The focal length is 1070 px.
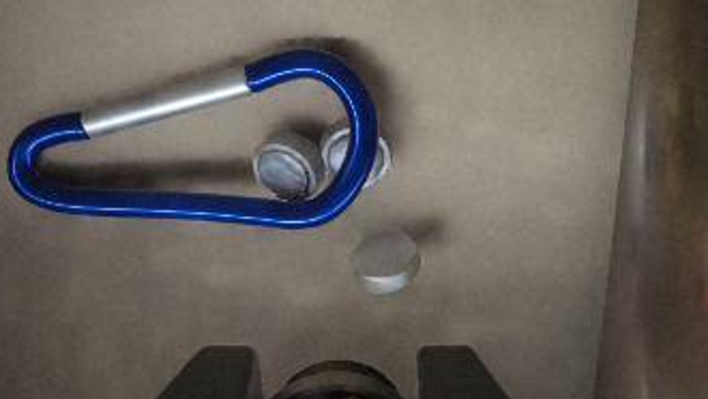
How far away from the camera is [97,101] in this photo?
0.422ft

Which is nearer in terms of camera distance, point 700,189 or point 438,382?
point 438,382

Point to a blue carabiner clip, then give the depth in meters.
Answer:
(20,172), 0.130 meters

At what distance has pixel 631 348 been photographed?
132mm

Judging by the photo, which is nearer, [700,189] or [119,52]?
[700,189]

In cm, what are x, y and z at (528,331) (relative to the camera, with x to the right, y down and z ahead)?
(2.4, 1.8, 14.6)

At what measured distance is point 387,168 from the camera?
0.130 metres

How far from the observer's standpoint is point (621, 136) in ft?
0.427

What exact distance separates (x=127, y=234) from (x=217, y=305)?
1.6 cm

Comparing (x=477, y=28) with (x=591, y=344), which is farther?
(x=591, y=344)

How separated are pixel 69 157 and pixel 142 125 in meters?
0.010

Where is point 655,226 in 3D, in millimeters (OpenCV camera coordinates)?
(34, 3, 119)

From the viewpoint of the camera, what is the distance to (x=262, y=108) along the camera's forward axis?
129mm

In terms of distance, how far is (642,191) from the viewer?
124mm

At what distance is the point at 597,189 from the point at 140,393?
0.230 feet

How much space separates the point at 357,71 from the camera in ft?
0.415

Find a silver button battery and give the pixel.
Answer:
(301, 179)

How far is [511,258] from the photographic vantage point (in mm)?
140
